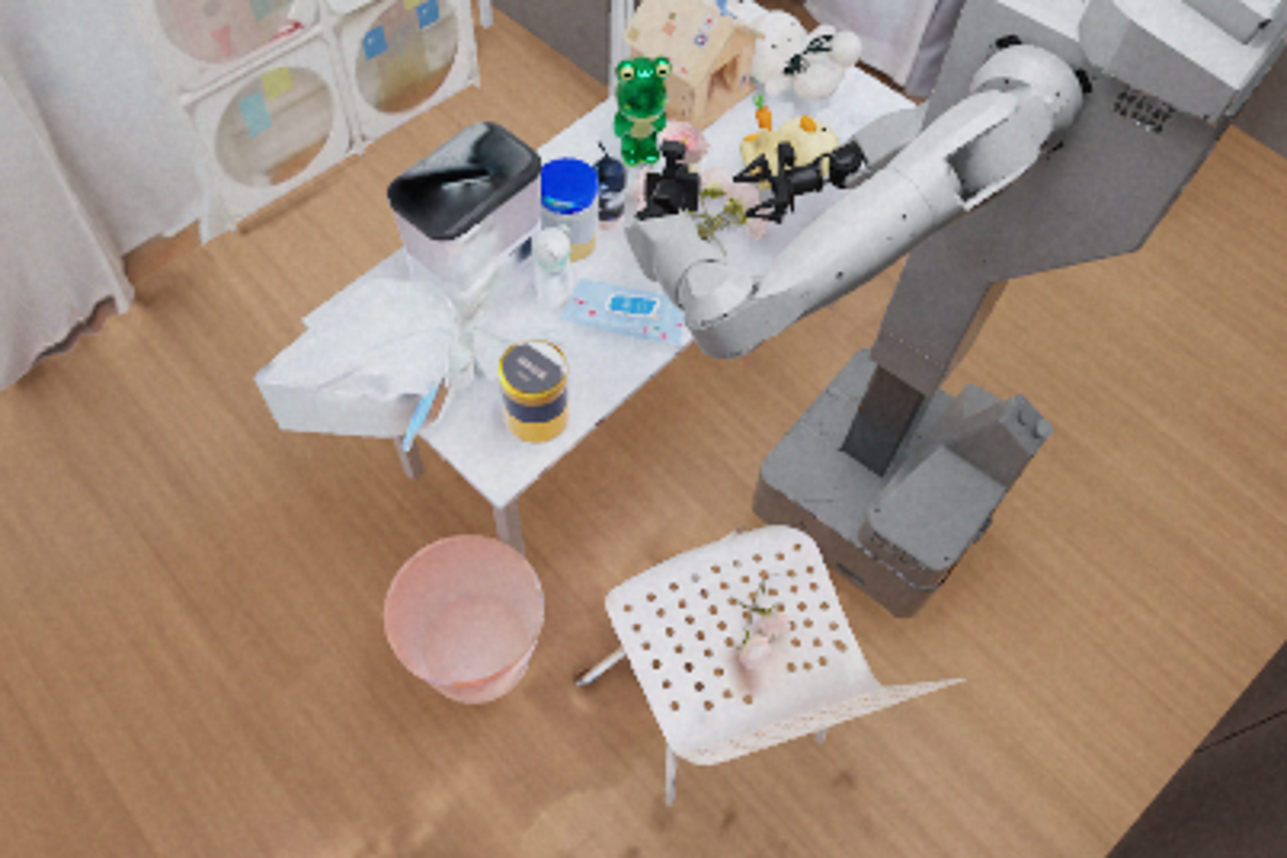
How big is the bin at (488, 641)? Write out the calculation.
Real span ≈ 35.1 cm
Edge pixels: (430, 684), (501, 541)
Span in the image = √((501 − 430)² + (684 − 541)²) = 160 px
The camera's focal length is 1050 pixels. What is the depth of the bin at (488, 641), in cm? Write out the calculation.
Distance = focal length × real span ÷ span in the image = 1050 × 35.1 ÷ 160 = 230.3 cm
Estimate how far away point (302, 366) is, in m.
1.892
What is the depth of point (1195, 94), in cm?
130.8
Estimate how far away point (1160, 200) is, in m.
1.486
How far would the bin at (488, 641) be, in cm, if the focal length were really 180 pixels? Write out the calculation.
Distance = focal length × real span ÷ span in the image = 180 × 35.1 ÷ 160 = 39.5 cm
